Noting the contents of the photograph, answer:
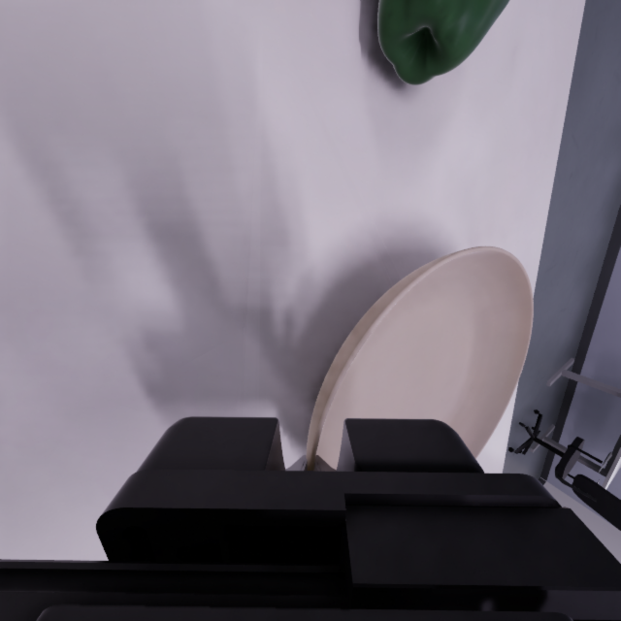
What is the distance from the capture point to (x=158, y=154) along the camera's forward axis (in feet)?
0.358

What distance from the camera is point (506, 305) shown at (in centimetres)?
20.5

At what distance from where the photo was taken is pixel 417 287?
0.522 feet

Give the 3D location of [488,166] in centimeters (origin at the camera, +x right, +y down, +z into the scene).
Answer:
(15.9, -12.8, 22.0)

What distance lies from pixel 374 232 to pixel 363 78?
0.287ft

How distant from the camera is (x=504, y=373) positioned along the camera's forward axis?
234 mm

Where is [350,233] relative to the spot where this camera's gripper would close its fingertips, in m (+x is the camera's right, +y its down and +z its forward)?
(0.028, -0.139, 0.029)

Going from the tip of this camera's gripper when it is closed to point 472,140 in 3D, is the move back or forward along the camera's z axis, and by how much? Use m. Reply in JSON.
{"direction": "forward", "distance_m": 0.060}

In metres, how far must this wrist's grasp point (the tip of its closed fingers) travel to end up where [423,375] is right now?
0.111

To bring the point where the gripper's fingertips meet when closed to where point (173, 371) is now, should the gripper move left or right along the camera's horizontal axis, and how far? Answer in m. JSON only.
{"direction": "left", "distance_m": 0.076}

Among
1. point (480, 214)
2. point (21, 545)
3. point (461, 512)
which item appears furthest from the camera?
point (480, 214)

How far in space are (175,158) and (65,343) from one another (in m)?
0.097

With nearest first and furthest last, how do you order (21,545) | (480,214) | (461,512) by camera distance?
(461,512)
(21,545)
(480,214)

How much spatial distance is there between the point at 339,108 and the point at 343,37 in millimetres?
32

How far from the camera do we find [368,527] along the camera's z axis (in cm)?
2.9

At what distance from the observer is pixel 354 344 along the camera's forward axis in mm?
114

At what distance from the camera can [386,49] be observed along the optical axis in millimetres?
127

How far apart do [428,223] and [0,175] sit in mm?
239

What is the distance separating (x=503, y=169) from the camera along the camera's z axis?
231 mm

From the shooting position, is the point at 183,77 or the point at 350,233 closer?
the point at 183,77

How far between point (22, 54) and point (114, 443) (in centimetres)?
16.7

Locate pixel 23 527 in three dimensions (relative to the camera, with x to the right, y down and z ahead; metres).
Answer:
(-0.144, 0.109, 0.124)

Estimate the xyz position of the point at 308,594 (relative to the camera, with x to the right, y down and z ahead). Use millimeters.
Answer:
(0, 33, 28)

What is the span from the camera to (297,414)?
0.631 ft

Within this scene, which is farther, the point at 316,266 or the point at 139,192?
the point at 316,266

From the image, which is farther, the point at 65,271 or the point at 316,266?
the point at 316,266
